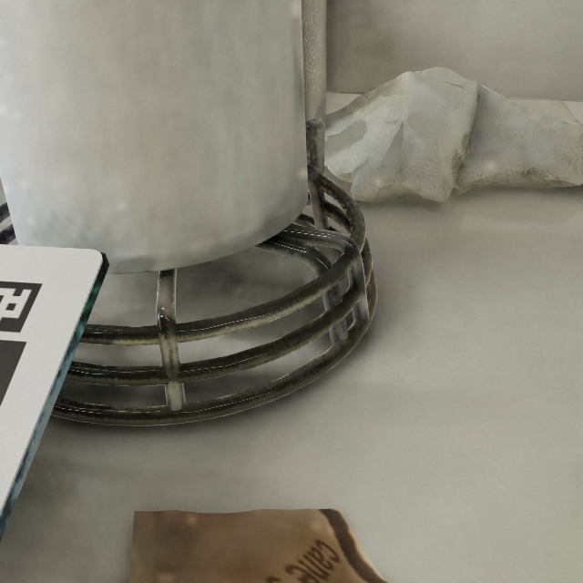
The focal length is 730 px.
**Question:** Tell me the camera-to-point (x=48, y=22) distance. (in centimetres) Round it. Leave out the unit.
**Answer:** 20

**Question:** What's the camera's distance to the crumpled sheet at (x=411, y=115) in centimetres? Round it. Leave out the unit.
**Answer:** 36

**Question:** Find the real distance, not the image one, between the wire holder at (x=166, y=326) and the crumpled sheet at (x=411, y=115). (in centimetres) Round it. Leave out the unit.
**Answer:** 19

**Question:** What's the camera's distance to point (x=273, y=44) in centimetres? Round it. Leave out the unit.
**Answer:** 22

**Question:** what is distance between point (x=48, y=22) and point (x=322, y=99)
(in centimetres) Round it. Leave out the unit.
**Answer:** 34

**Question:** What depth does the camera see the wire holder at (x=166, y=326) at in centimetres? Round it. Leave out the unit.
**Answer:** 22

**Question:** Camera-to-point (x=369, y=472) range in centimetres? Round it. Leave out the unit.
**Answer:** 22

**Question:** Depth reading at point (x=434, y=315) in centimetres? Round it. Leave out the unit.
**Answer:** 29

